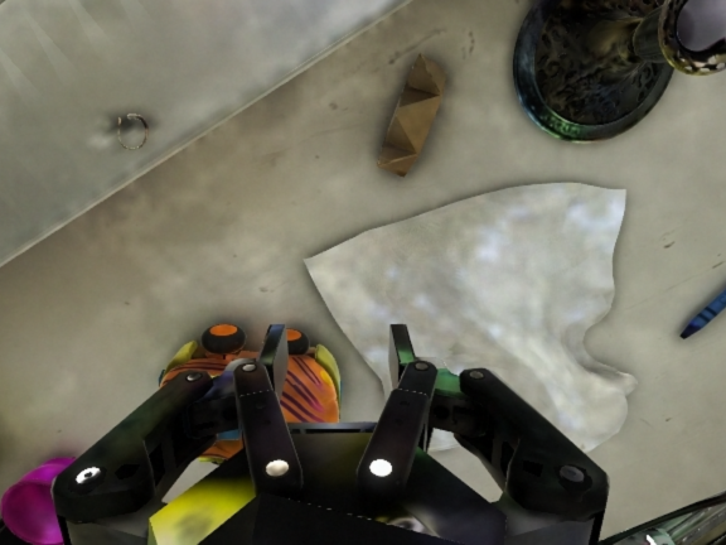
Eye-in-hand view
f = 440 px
> How much should the end effector move right or left, up or down, and forward or back to get to the dark candlestick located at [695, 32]?
[a] 157 millimetres left, 135 millimetres up, 30 millimetres forward [b] 157 millimetres left, 135 millimetres down, 30 millimetres forward [c] 157 millimetres right, 135 millimetres down, 30 millimetres forward [d] 157 millimetres right, 135 millimetres up, 30 millimetres forward
[d]
> How distant is the wooden block from the gripper fingertips?
[a] 197 millimetres [b] 284 millimetres [c] 95 millimetres [d] 137 millimetres
[d]
